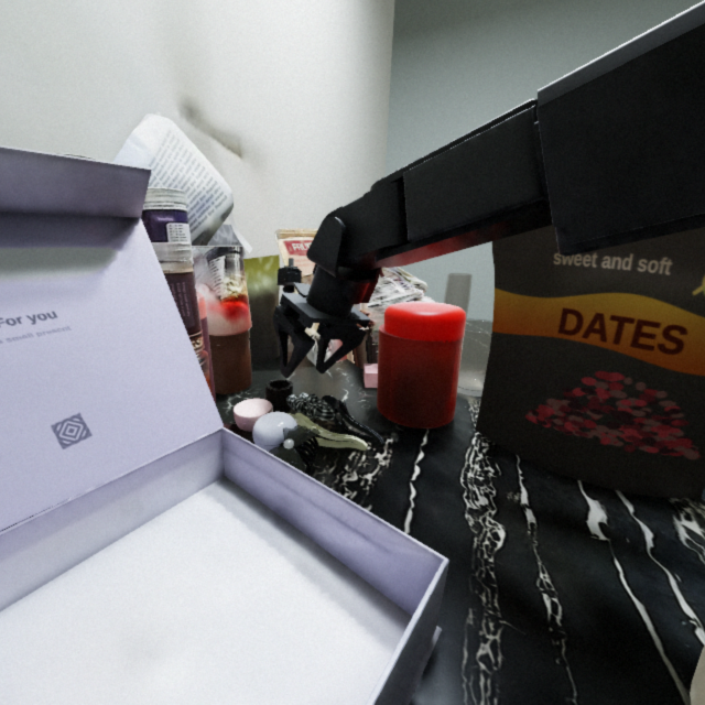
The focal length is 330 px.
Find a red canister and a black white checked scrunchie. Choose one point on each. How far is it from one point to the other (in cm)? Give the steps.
Red canister: pixel (429, 379), depth ≈ 40.4 cm
Black white checked scrunchie: pixel (325, 413), depth ≈ 40.4 cm
Difference in the image plane ≈ 13.3 cm
Depth difference = 40.4 - 40.4 = 0.0 cm
Straight-line distance = √(difference in the image plane² + depth difference²) = √(13.3² + 0.0²) = 13.3 cm
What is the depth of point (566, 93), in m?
0.188
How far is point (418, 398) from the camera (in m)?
0.413
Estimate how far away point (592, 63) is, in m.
0.187
